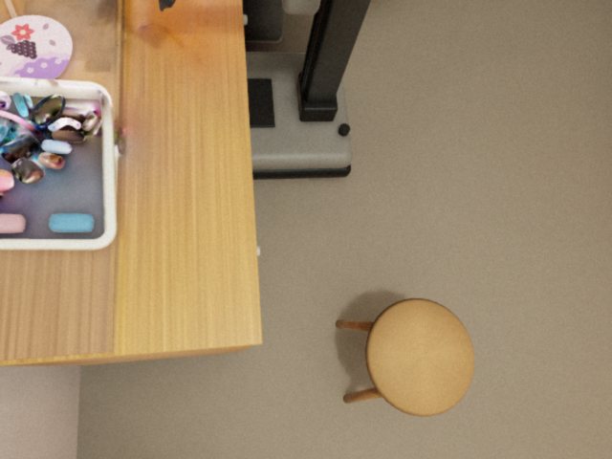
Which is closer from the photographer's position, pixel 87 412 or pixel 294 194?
pixel 87 412

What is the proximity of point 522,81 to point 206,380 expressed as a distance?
1890 mm

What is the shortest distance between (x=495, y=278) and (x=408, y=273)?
36.2 cm

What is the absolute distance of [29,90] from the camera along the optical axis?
893 mm

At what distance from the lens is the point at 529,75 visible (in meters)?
2.148

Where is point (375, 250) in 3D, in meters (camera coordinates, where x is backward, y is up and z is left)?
(-1.794, -0.080, -0.271)

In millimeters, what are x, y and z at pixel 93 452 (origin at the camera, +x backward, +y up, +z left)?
(-1464, -712, 679)

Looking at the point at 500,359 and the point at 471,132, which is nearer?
the point at 500,359

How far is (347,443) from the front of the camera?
62.28 inches

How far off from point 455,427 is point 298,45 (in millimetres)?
1661

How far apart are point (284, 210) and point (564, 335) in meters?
1.207

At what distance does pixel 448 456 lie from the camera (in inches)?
63.67

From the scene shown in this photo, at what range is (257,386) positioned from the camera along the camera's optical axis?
159.1 centimetres

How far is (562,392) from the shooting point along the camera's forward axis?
5.717 feet

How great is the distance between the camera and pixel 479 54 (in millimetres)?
2140

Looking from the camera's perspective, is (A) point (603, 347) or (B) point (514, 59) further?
(B) point (514, 59)

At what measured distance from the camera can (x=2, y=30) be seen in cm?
94.8
